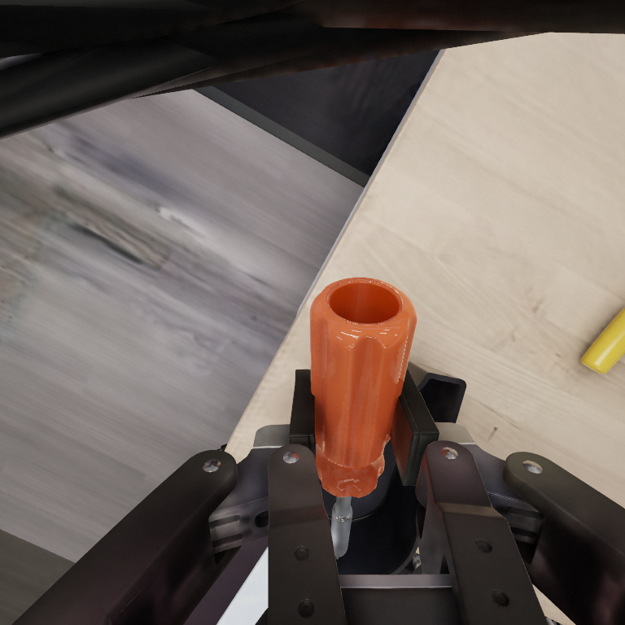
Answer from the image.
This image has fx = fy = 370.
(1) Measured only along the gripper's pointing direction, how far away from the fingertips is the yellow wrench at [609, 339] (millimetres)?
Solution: Approximately 137 millimetres.
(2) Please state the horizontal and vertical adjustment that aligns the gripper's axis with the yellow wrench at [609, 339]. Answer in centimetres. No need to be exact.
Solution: 21 centimetres to the right / 5 centimetres down.
